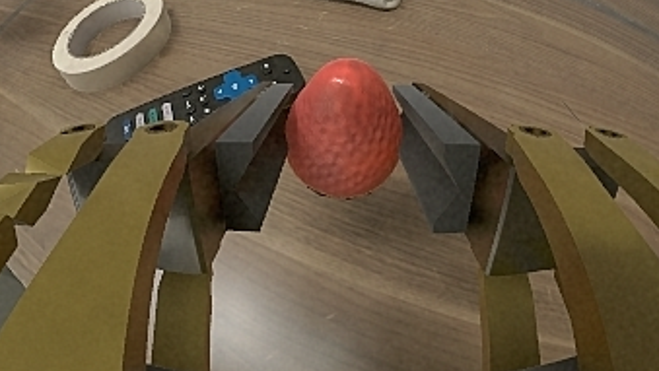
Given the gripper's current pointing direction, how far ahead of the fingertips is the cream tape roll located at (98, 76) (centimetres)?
10.6 centimeters
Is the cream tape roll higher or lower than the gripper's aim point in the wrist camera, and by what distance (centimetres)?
Up 0.2 centimeters
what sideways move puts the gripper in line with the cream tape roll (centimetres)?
Left 18.8 centimeters
